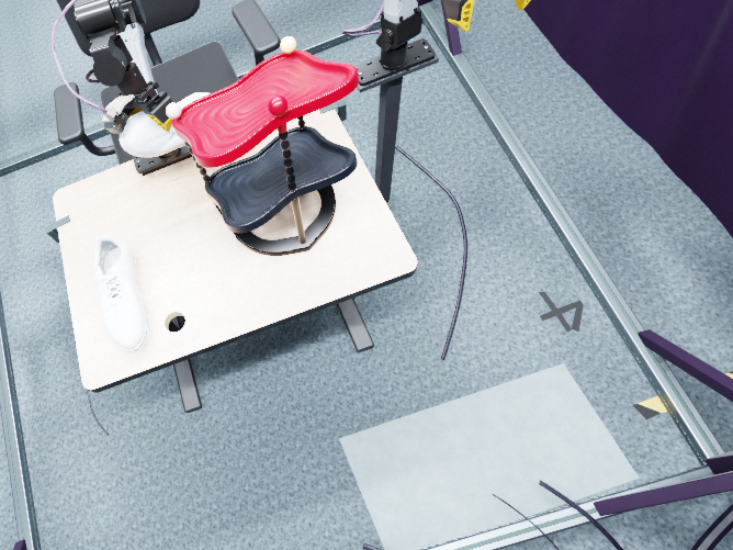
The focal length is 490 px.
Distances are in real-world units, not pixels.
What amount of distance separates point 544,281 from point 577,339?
0.20 meters

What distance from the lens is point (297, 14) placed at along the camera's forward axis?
2346mm

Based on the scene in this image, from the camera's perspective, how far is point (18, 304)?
5.458ft

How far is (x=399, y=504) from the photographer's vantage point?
145.9 centimetres

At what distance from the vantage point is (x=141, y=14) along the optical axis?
1.06m

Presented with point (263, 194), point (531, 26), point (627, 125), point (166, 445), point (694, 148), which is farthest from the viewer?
point (531, 26)

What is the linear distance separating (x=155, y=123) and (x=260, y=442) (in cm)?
100.8

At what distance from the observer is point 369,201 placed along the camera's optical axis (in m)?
1.19

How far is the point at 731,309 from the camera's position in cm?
176.5

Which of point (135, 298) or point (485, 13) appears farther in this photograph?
point (485, 13)

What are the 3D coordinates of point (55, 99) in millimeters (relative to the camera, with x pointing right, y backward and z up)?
(-951, -1320, 539)

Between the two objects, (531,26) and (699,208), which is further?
(531,26)

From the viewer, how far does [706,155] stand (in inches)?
72.10

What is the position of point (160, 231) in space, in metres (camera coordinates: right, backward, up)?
(-0.526, -1.144, 0.111)

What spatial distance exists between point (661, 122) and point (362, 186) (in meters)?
1.20

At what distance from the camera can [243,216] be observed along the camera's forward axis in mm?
946

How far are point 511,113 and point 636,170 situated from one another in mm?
451
